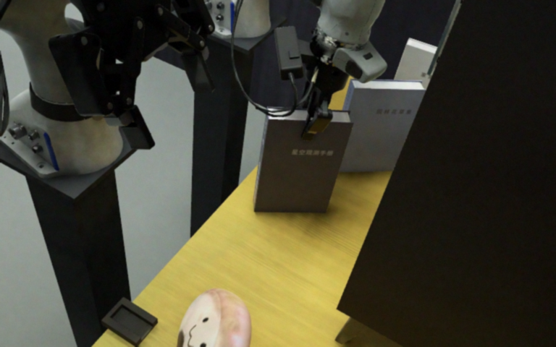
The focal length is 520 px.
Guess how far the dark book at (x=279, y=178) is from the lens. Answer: Around 1.071 metres.
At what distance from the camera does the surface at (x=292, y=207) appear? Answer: Around 1.140 metres.
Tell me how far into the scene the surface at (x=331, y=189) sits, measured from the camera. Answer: Around 1.110 metres.
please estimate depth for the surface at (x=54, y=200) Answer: Around 0.985 metres.
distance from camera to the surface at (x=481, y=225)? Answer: Around 0.620 metres.
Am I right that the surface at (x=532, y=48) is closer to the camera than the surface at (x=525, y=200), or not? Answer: Yes.
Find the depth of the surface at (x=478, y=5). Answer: Around 0.476 metres.
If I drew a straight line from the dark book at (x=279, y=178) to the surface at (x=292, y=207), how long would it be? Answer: Around 0.098 metres.
